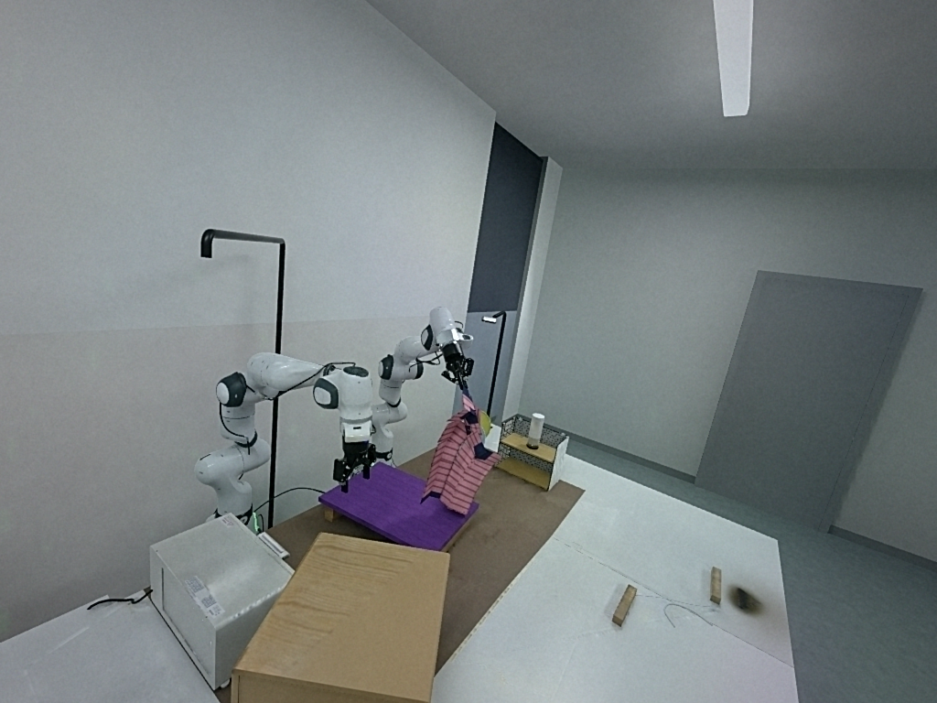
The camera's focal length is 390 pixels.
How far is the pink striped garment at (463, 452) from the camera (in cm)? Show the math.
True size ≈ 21.6 cm
Edge pixels: (437, 442), (494, 464)
Apparent size = √((494 − 437)² + (464 − 442)²) = 61 px
Depth = focal length × true size / apparent size = 390 × 21.6 / 61 = 138.1 cm
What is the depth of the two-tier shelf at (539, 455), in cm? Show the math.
True size ≈ 34.6 cm
Edge pixels: (498, 441), (562, 464)
Apparent size = √((562 − 498)² + (464 − 441)²) = 68 px
Depth = focal length × true size / apparent size = 390 × 34.6 / 68 = 198.4 cm
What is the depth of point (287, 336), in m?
1.995
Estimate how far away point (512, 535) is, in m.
1.586
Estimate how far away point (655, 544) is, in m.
1.673
